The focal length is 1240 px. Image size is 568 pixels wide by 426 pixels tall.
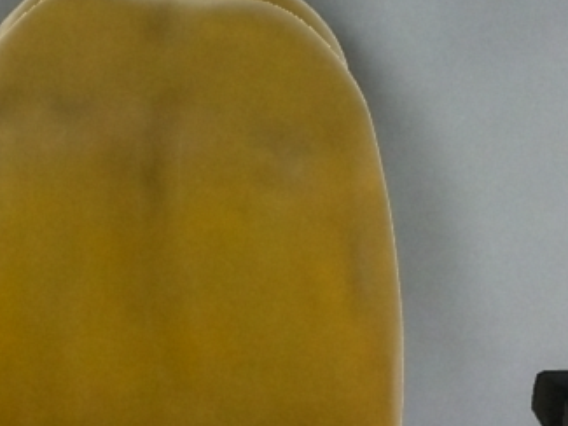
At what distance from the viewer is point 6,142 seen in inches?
5.89

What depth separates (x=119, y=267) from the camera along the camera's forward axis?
152 mm

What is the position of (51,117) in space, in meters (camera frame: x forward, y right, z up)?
(0.148, -0.028, 0.011)

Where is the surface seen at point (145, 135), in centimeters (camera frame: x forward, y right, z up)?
(15.1, -1.7, 1.0)

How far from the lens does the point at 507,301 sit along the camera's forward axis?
23.0cm

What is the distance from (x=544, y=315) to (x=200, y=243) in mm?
101

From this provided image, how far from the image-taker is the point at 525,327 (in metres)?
0.233

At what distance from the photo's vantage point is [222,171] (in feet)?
0.493

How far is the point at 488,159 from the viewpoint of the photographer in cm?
21.6

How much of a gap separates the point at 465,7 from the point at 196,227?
7.4 cm

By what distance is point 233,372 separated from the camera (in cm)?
15.7

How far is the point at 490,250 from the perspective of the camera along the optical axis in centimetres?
22.5
